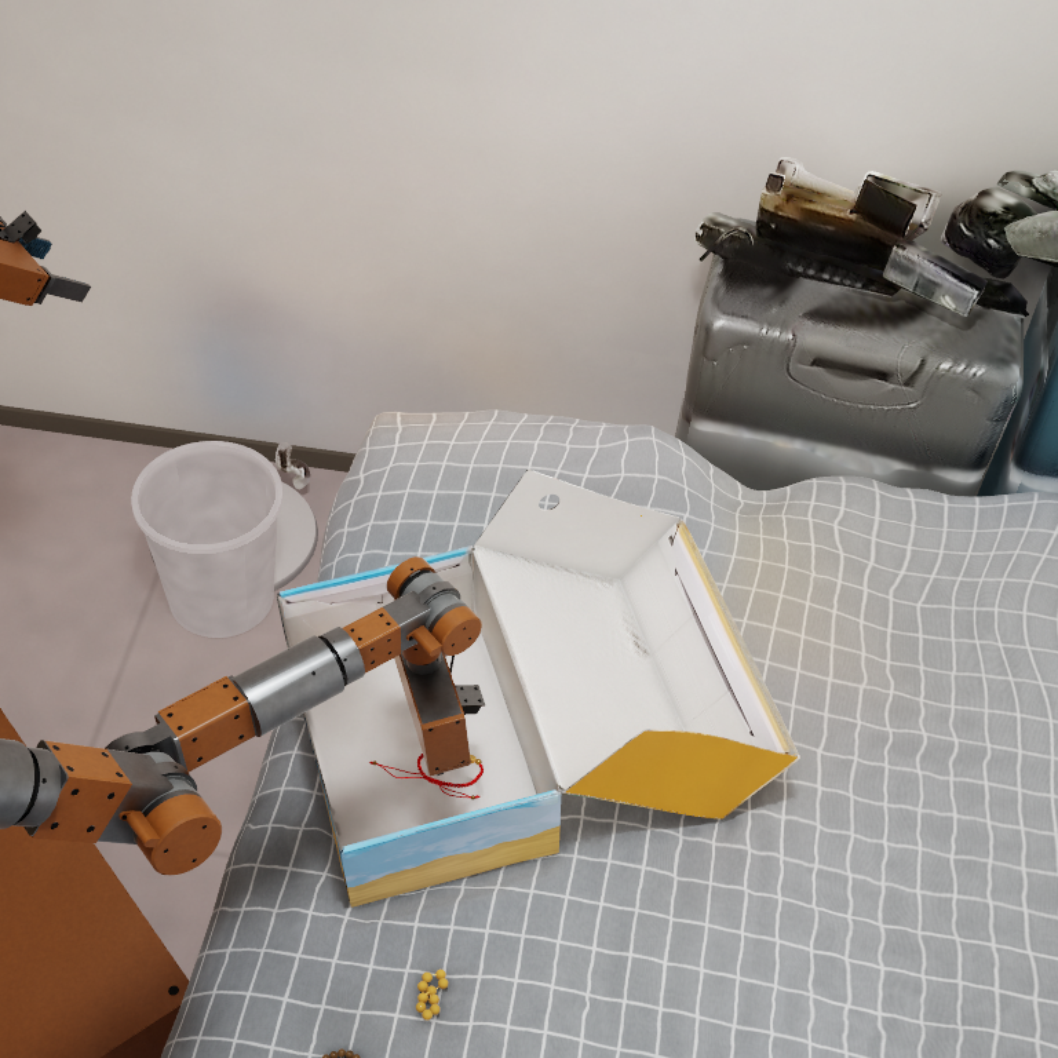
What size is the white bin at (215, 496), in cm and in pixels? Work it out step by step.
Actual span ~ 31.4 cm
Edge pixels: (206, 440), (206, 636)
Span in pixels = 636 - 440 = 196 px
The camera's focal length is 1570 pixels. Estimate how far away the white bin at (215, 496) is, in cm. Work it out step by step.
Depth = focal length * actual span / span in pixels = 1570 * 31.4 / 196 = 251.5 cm
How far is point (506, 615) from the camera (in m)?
1.749
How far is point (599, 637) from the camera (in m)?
1.832
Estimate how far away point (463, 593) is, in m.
1.857
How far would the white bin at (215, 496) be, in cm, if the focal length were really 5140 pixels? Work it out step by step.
Depth = focal length * actual span / span in pixels = 5140 * 31.4 / 196 = 823.4 cm
